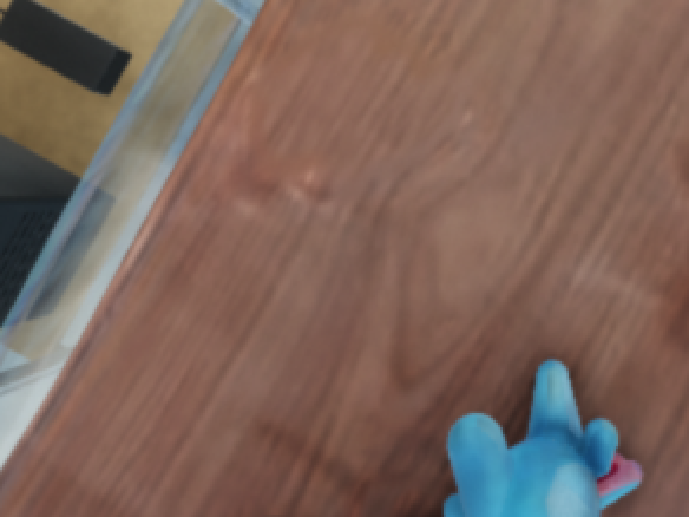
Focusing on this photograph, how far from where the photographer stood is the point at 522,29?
0.24 meters

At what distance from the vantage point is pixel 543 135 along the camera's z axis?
24.5cm

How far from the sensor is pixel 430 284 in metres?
0.26

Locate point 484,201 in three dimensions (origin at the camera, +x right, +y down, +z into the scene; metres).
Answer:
(0.055, -0.022, 0.253)

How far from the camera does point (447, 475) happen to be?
0.27 metres

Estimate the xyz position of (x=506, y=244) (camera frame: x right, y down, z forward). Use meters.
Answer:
(0.063, -0.005, 0.252)

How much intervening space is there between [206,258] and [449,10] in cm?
13.5

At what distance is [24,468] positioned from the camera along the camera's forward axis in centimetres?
29.8

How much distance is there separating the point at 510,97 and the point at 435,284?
0.08 metres

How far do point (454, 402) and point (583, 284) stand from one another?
0.221 feet

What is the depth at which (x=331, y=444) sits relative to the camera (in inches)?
10.76

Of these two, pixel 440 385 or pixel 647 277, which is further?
pixel 440 385

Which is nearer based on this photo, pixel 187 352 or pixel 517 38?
pixel 517 38

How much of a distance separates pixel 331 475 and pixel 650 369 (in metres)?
0.13

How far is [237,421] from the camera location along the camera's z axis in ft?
0.92

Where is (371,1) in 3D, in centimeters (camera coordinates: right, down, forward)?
(1.1, -10.1, 25.4)

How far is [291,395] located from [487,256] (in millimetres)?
92

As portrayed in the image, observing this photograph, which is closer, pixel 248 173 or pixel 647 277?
pixel 647 277

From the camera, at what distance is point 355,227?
0.866ft

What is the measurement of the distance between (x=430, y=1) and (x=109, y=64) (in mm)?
663

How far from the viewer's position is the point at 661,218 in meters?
0.24
